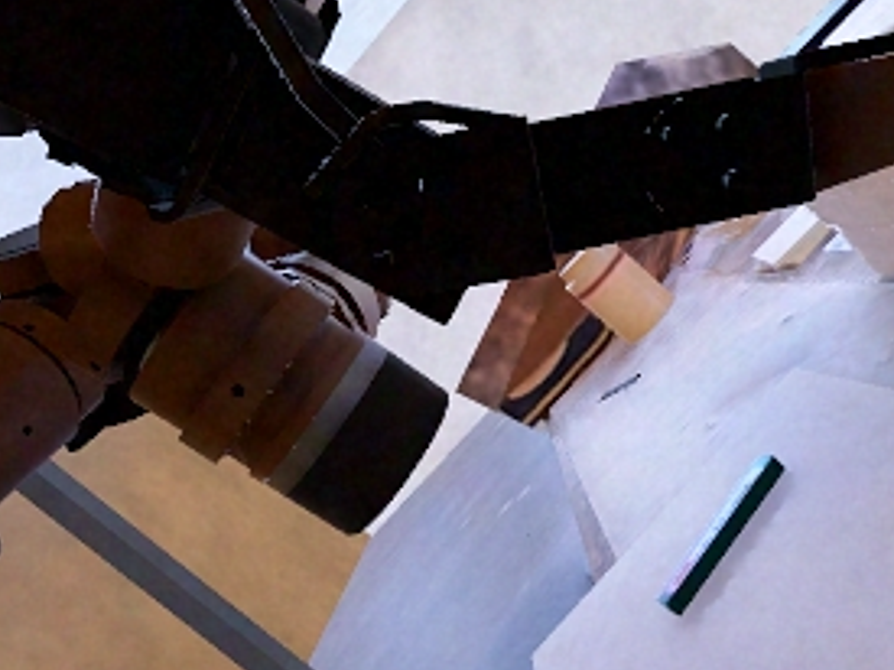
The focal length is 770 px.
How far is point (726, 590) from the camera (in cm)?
44.1
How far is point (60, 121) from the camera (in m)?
0.115
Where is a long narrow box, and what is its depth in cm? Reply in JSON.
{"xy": [703, 561], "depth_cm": 46.5}
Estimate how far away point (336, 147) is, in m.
0.110
